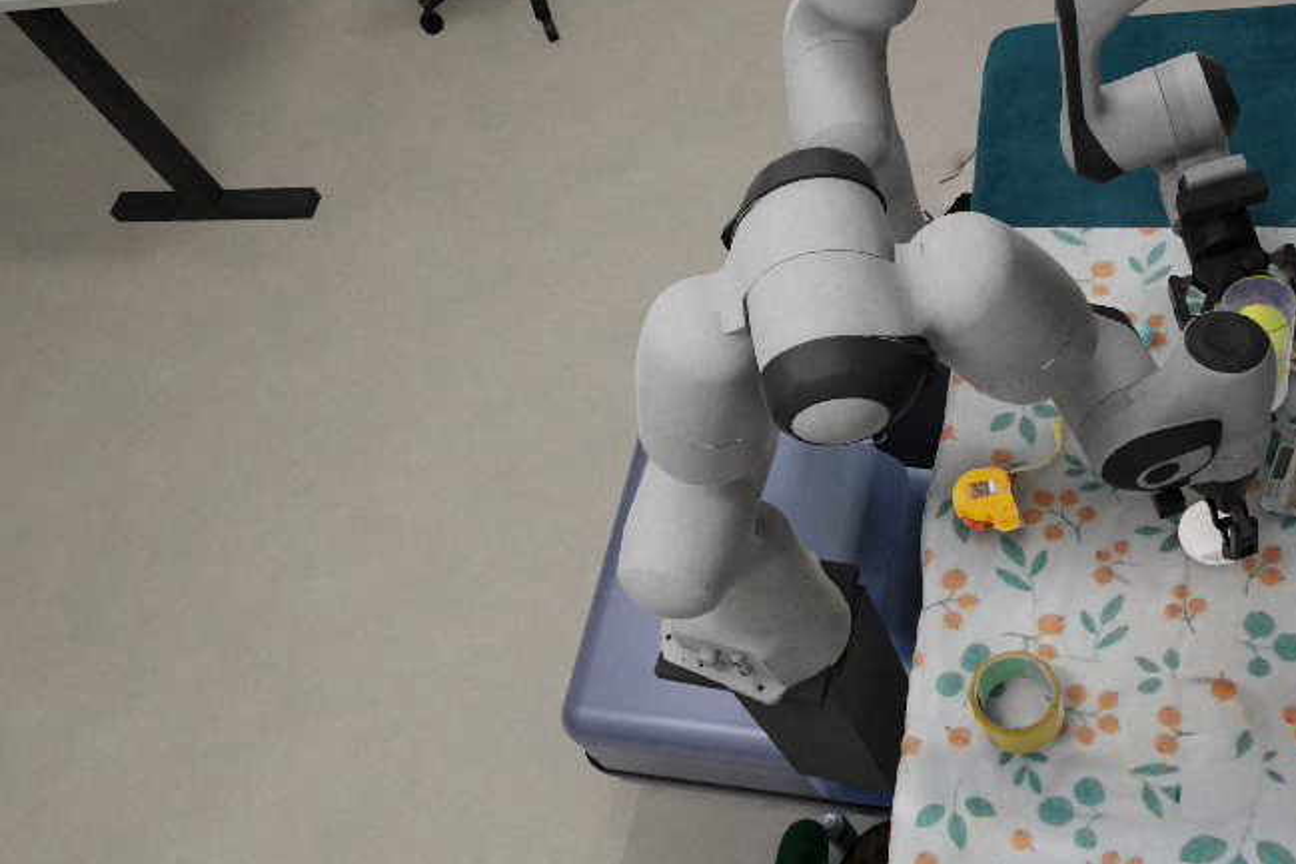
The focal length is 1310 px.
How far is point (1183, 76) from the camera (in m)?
1.371
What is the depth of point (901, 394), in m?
0.874
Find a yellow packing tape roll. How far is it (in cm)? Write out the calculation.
Pixel: (1015, 739)
Opposite edges: (1006, 652), (1026, 751)
Span in the image = sqrt((1026 - 1006)^2 + (751 - 652)^2) = 101 px
Real span ≈ 10.4 cm
Distance = focal length * real span / span in the image = 1310 * 10.4 / 101 = 134.9 cm
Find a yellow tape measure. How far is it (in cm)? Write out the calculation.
Pixel: (981, 509)
Opposite edges: (953, 498), (1013, 498)
Span in the image = 1013 - 953 = 60 px
Real span ≈ 6.8 cm
Distance = focal length * real span / span in the image = 1310 * 6.8 / 60 = 148.5 cm
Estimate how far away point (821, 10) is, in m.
1.294
